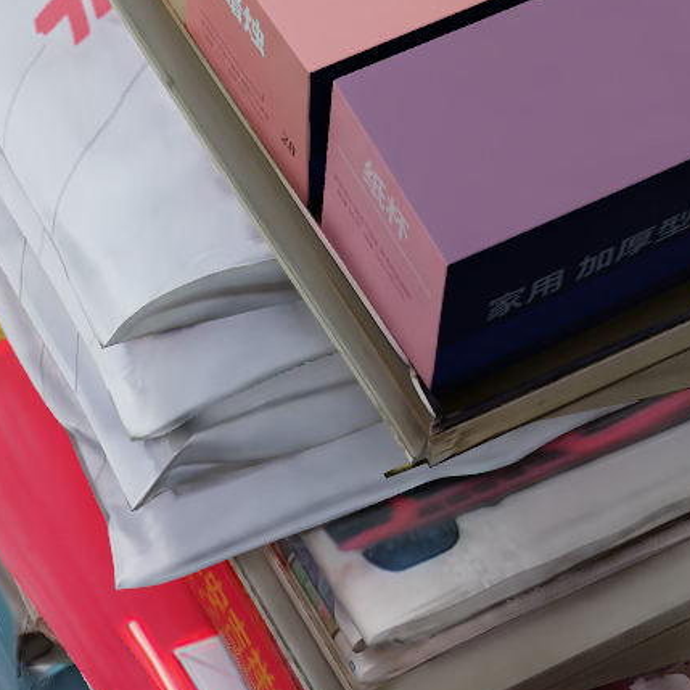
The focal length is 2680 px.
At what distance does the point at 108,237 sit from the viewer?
120.9 centimetres

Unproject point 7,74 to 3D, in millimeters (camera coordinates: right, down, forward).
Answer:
(-160, -128, 1268)

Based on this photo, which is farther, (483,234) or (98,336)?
(98,336)

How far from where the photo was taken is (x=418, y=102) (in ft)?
3.403

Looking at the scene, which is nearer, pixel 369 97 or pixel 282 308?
pixel 369 97

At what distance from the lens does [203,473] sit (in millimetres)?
1264

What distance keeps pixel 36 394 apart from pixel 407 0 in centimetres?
76.5

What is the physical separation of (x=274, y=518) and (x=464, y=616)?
102 mm

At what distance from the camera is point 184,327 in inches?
48.52

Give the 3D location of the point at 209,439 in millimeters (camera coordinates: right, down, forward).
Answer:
(-62, 44, 1241)

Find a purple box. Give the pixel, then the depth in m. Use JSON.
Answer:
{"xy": [653, 134], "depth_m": 1.036}

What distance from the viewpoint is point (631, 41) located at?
3.471 feet

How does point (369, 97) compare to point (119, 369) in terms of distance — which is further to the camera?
point (119, 369)

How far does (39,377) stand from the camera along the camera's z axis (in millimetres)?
1322

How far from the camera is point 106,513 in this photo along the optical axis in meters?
1.297

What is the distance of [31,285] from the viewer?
1297mm

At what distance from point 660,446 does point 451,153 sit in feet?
1.163

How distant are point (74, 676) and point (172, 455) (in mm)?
1023
